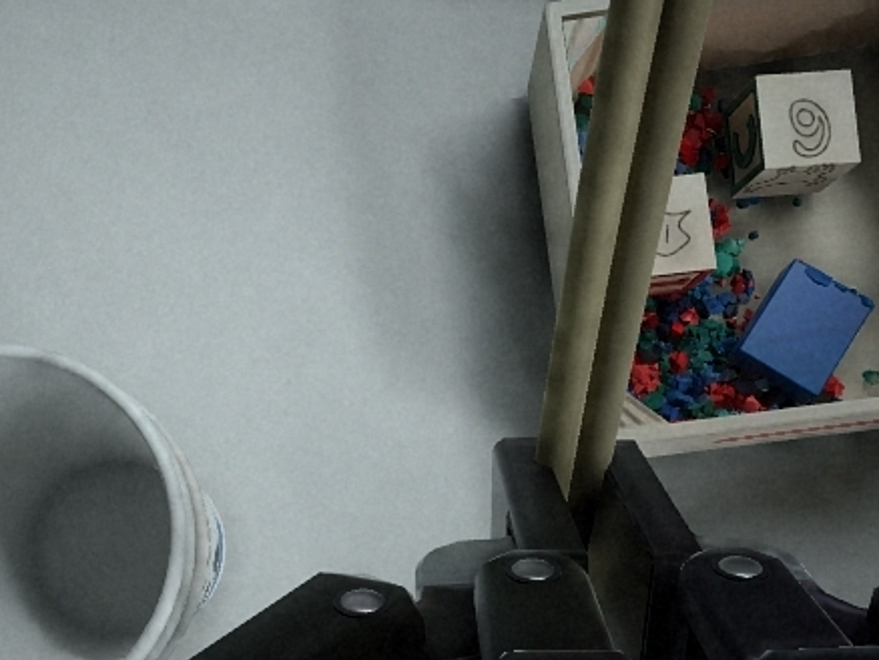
The blue block @ 801,319 lies at roughly 38 centimetres from the camera.
The real width of the number block @ 775,133 is roughly 4 centimetres.
